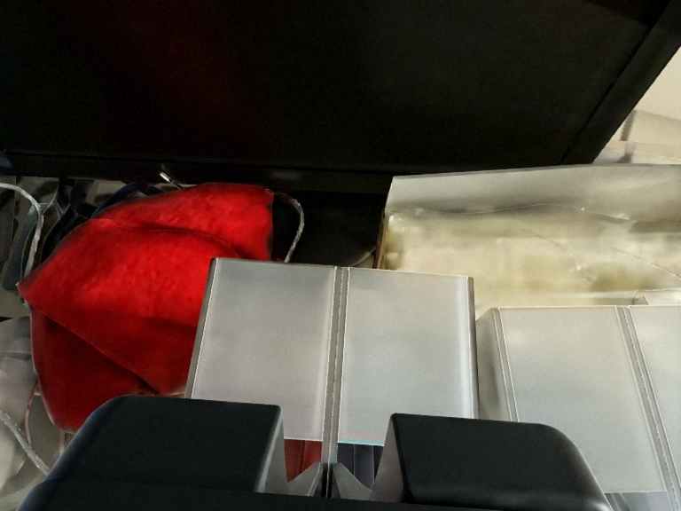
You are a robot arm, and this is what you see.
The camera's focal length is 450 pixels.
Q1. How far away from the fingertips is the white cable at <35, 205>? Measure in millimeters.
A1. 300 millimetres

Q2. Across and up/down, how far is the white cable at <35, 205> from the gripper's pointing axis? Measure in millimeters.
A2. 223 millimetres to the left; 23 millimetres up

